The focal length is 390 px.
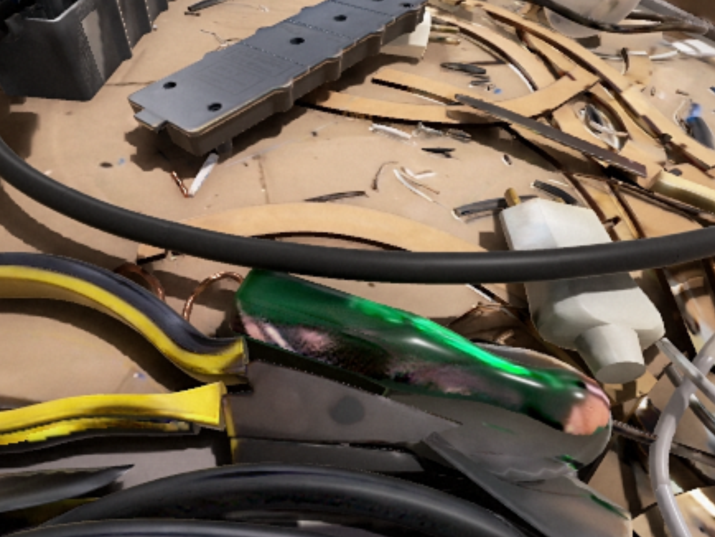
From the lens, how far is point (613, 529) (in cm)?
8.5

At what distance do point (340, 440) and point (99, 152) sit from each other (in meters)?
0.15

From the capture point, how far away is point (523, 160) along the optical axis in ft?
0.63

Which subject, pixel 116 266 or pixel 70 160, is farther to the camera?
pixel 70 160

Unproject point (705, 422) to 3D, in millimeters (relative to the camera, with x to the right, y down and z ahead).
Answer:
(82, 37, 102)

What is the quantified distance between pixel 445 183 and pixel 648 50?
0.22m

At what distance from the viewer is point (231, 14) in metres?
0.25

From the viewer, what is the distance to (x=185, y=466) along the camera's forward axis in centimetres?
9.2

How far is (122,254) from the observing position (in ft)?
0.41

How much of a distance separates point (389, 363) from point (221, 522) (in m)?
0.05

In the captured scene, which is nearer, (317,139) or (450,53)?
(317,139)

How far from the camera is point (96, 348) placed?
0.10 meters

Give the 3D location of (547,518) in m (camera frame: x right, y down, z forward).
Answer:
(0.038, 0.051, 0.081)

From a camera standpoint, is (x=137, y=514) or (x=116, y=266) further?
(x=116, y=266)

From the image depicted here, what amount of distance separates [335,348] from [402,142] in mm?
122

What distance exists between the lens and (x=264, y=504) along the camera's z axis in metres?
0.07

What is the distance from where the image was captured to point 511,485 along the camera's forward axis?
87 mm
